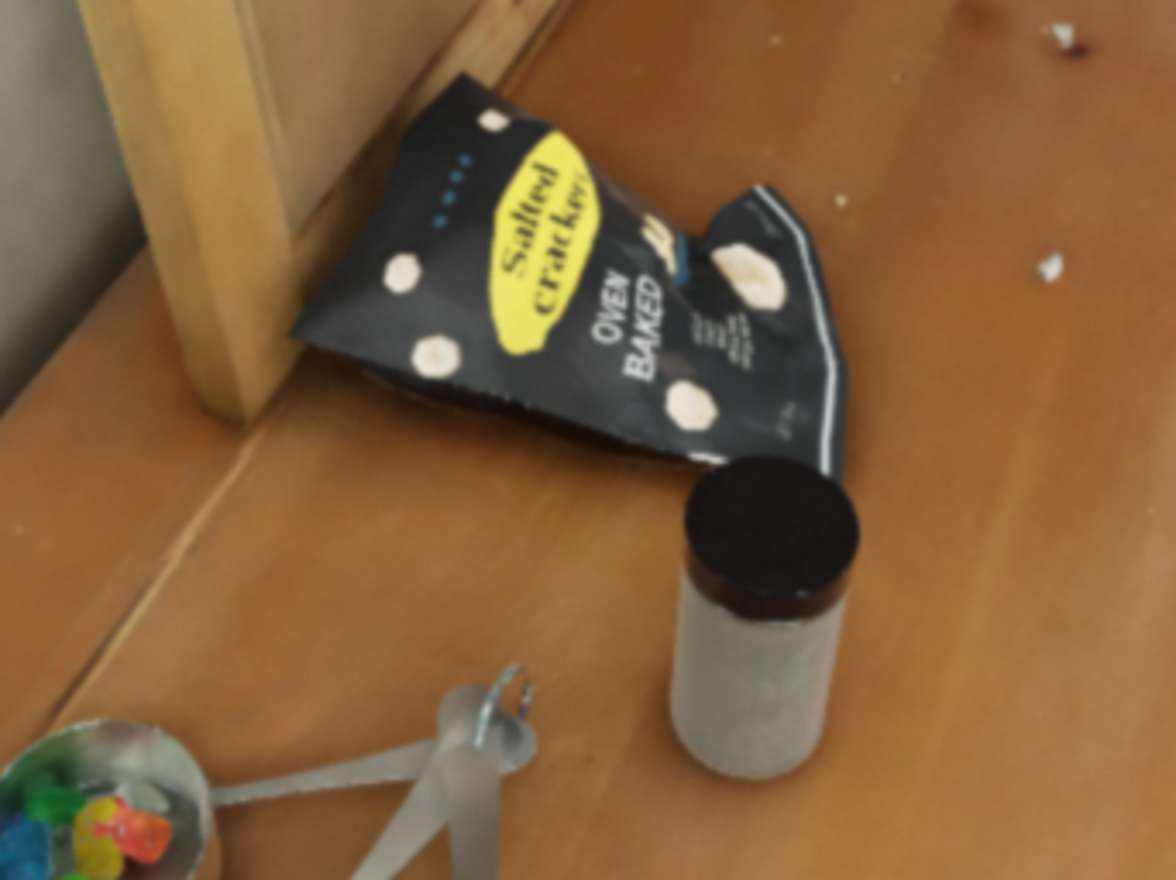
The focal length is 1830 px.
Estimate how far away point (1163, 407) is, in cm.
60.3
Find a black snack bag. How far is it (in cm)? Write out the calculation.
Location: (610, 328)
Endpoints: (375, 211), (849, 387)
Size in pixels = sqrt((849 - 375)^2 + (387 - 211)^2) = 506 px
Real size: about 16.5 cm
Depth = focal length * real size / size in pixels = 1830 * 16.5 / 506 = 59.7 cm
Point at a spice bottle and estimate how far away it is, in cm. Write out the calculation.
Location: (761, 678)
Endpoints: (674, 663), (827, 688)
Size in pixels = sqrt((827 - 674)^2 + (688 - 663)^2) = 155 px
Real size: about 4.1 cm
Depth = focal length * real size / size in pixels = 1830 * 4.1 / 155 = 48.4 cm
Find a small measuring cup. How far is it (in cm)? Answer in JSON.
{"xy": [135, 747], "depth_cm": 50.6}
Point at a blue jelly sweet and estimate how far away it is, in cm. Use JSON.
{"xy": [22, 847], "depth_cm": 48.8}
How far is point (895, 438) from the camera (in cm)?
59.8
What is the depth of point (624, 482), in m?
0.589
